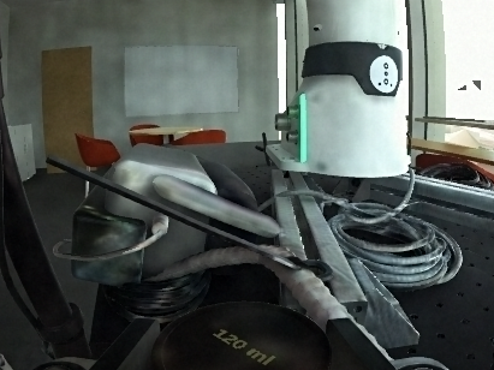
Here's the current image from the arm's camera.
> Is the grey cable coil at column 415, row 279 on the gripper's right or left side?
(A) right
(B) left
(A)
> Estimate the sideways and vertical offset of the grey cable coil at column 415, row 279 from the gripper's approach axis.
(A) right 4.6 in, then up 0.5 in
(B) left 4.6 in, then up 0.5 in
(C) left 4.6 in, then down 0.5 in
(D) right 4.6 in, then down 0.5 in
(D)
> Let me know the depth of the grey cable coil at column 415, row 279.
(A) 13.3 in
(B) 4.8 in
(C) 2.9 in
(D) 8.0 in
(D)
